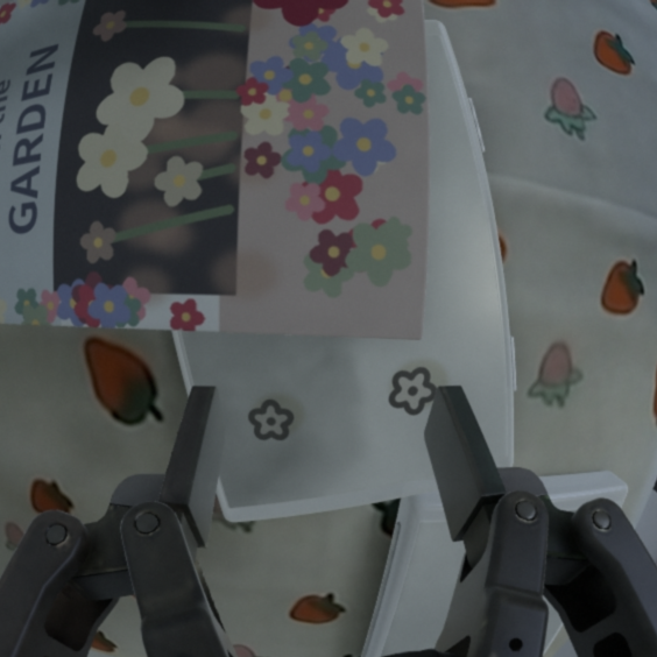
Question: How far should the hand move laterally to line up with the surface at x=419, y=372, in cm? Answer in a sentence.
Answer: Centering the tool tip on the surface at x=419, y=372 calls for a sideways translation of 3.8 cm right.

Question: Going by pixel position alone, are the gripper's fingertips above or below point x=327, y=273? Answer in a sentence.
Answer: The gripper's fingertips appear below point x=327, y=273 in the image.

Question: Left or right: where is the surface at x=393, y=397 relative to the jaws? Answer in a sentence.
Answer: With the gripper as reference, the surface at x=393, y=397 sits to the right.

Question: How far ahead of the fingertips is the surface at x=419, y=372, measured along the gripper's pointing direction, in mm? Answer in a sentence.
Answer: The approach depth from the fingertips to the surface at x=419, y=372 is about 32 mm.

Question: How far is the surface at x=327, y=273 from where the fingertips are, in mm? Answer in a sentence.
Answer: Distance from the claw tips to the surface at x=327, y=273 is estimated at 37 mm.

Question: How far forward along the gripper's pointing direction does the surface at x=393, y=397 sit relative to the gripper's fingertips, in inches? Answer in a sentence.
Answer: Along where the gripper points, the separation between its tips and the surface at x=393, y=397 is 1.1 in.

